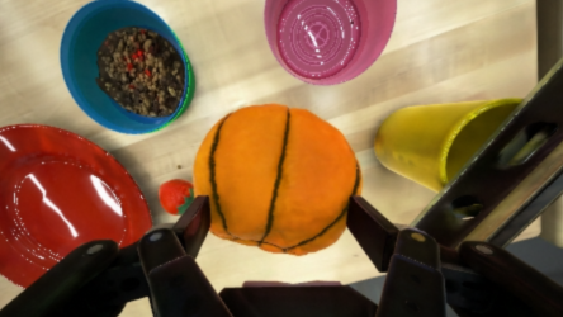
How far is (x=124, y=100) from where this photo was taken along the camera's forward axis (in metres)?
0.20

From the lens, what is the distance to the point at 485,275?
0.07 metres

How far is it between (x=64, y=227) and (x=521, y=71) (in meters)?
0.63

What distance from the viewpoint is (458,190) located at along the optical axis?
0.15 m

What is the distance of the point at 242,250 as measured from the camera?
27.9 centimetres

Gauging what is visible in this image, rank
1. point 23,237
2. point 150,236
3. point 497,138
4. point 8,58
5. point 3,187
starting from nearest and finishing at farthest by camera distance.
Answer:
point 150,236 → point 497,138 → point 8,58 → point 3,187 → point 23,237

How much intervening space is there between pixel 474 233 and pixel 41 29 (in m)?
0.45

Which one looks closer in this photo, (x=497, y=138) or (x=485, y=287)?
(x=485, y=287)

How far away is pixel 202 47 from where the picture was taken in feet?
0.69

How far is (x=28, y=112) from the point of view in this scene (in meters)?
0.21

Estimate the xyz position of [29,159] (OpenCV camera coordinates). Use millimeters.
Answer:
(-332, 1, 211)

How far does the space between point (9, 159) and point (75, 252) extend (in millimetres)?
316

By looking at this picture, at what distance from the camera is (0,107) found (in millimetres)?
204

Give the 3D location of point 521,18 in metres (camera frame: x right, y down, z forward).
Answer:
(0.263, -0.157, 0.237)

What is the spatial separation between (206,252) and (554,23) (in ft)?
1.72

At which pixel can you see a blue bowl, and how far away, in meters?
[79, 55], 0.165 meters

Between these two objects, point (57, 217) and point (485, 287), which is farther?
point (57, 217)

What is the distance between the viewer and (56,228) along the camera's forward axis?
240 millimetres

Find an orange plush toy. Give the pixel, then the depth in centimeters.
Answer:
(284,198), 10.6 centimeters
